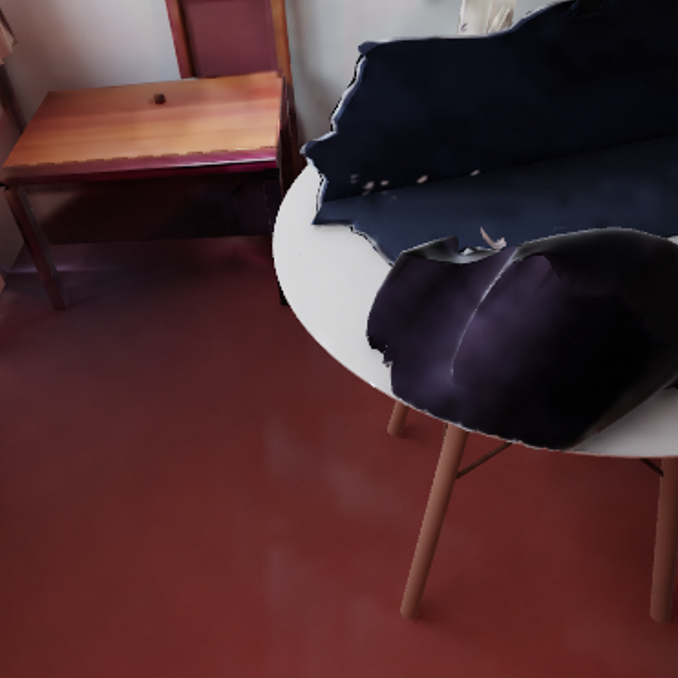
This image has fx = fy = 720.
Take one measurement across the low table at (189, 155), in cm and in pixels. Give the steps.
Actual size ≈ 86.9 cm
Endpoints: (13, 215), (290, 122)
Size in pixels = sqrt((290 - 13)^2 + (215 - 122)^2) = 292 px
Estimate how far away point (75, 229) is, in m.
2.002
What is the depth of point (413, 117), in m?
0.983
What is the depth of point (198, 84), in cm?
209.9
